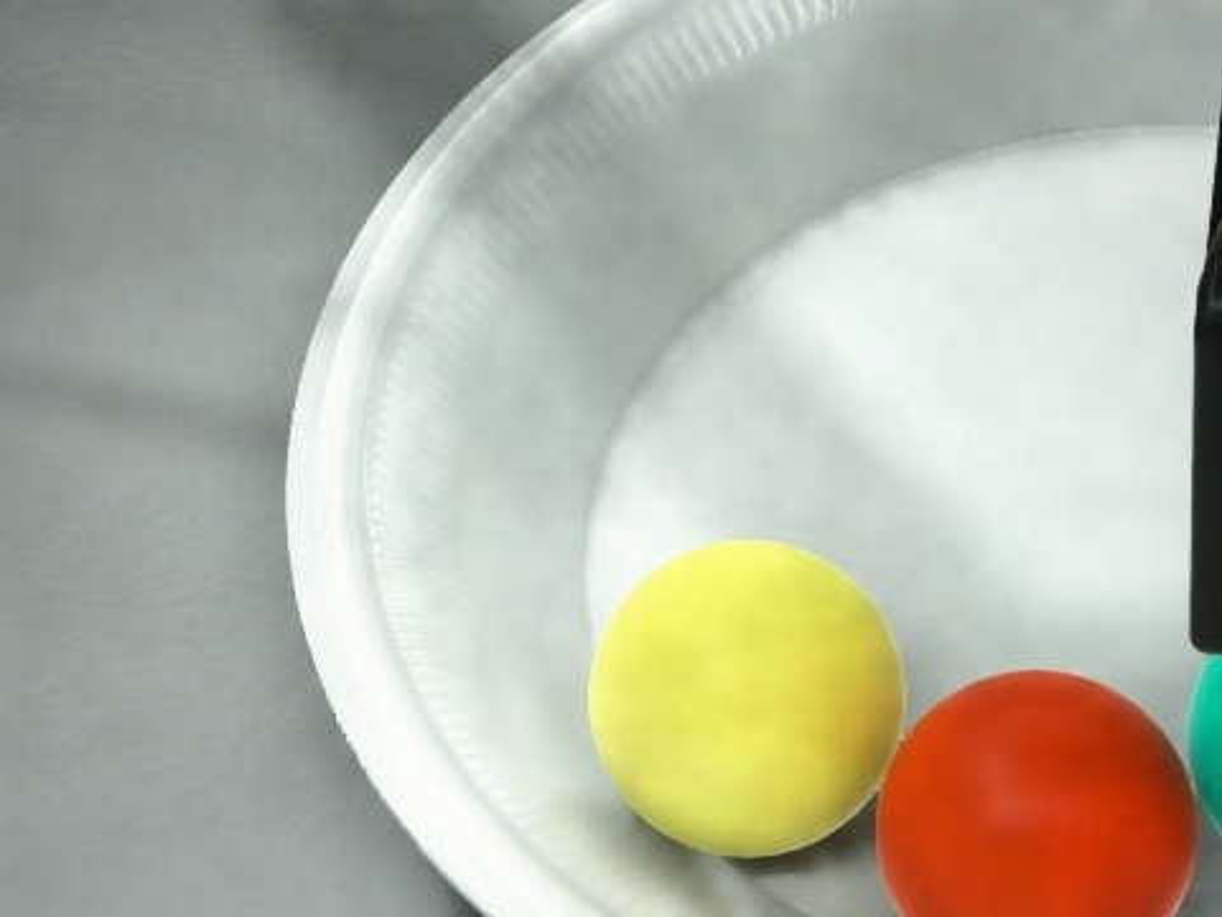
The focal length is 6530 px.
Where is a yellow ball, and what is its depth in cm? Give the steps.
Location: (729, 729)
Edges: (635, 586), (859, 809)
Span in pixels = √((859 - 635)² + (809 - 586)²) = 316 px
True span ≈ 3.9 cm
Depth = focal length · true span / span in pixels = 6530 · 3.9 / 316 = 80.6 cm
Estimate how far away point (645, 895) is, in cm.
80.1
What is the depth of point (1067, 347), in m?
0.887
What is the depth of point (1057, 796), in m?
0.785
